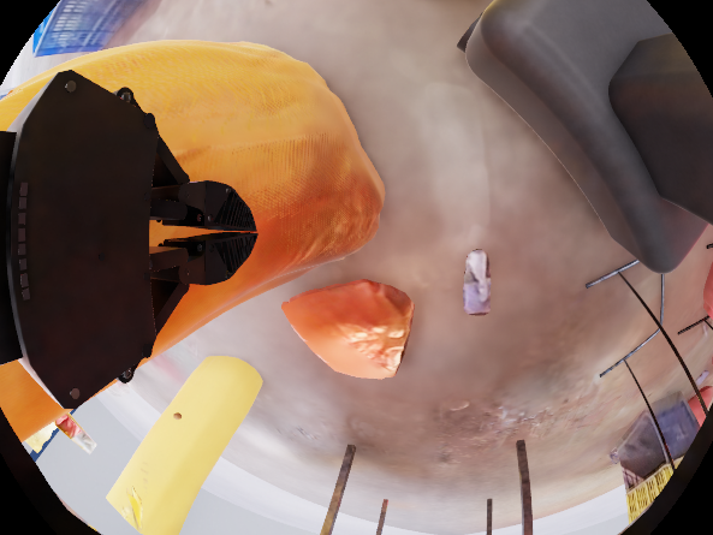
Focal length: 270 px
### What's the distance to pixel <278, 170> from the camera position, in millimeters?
About 230 mm.

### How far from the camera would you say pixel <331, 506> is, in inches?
About 31.4 in.

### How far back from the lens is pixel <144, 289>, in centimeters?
About 6.6 cm.

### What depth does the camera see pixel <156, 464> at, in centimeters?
About 49.9 cm.

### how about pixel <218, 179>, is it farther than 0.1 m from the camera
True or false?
True.

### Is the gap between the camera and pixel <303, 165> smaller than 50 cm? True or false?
True.

